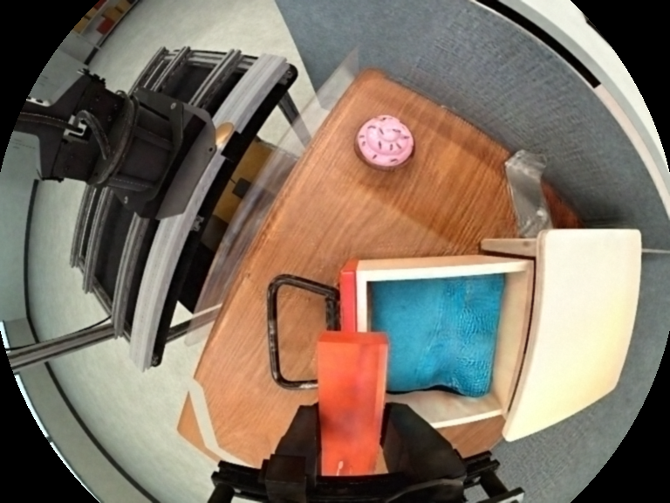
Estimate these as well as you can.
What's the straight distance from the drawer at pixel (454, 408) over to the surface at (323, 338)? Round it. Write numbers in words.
Thirteen centimetres

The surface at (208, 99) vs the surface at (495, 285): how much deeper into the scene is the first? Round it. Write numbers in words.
Ten centimetres

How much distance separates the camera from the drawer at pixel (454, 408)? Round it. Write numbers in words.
Thirteen centimetres

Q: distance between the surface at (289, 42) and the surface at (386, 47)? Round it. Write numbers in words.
One hundred twenty centimetres

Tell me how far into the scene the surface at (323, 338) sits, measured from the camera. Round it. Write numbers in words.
Nine centimetres

